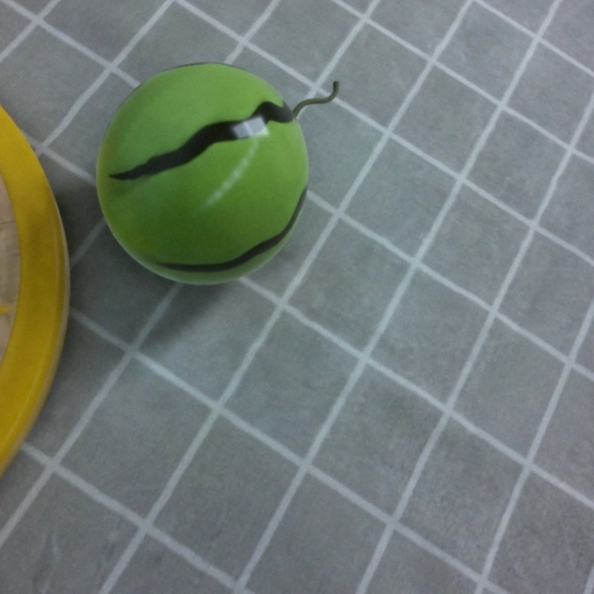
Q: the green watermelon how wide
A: My estimate is 6.8 centimeters.
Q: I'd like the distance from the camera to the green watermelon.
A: Maybe 18.3 centimeters.
